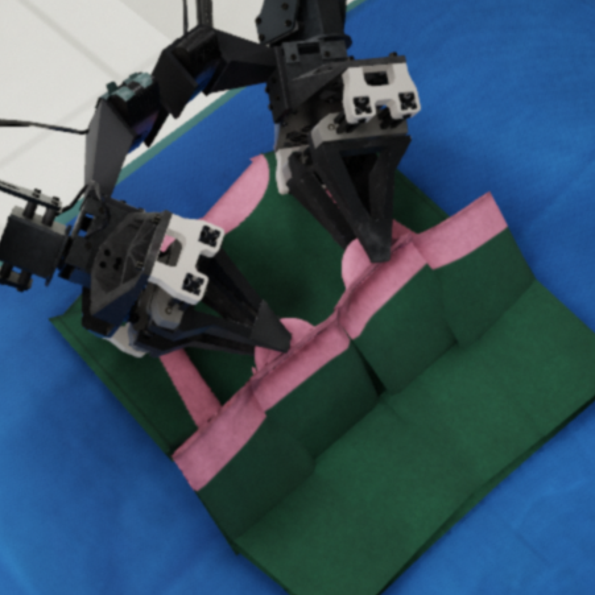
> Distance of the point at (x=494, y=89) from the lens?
90.4 cm
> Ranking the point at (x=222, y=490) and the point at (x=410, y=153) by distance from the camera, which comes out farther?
the point at (x=410, y=153)
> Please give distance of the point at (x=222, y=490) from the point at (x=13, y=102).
133.8 cm
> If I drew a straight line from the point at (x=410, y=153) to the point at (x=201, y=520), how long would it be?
33.5 cm
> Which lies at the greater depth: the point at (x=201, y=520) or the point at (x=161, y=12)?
the point at (x=161, y=12)
